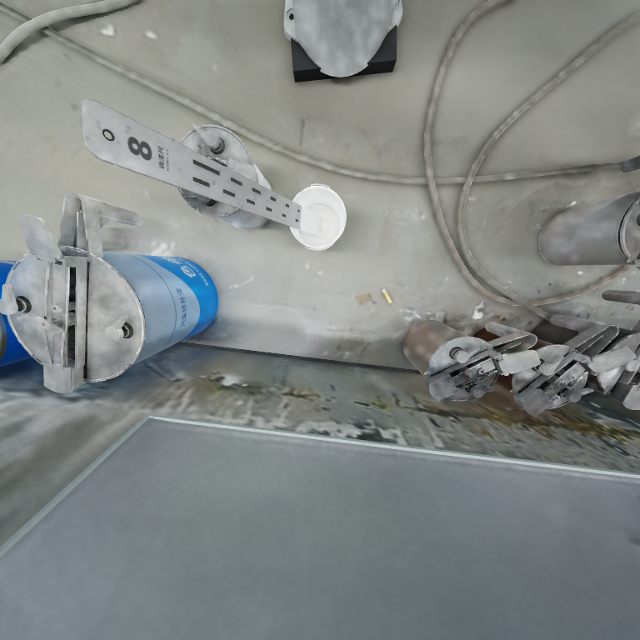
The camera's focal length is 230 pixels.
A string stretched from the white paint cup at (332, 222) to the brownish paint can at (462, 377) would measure 13 in.
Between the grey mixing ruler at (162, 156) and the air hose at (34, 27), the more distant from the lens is the air hose.
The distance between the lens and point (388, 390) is 17 in.
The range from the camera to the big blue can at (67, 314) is 10 in.
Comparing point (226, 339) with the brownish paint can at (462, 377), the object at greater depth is point (226, 339).
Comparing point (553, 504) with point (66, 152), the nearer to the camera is point (553, 504).
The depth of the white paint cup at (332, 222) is 16 in.
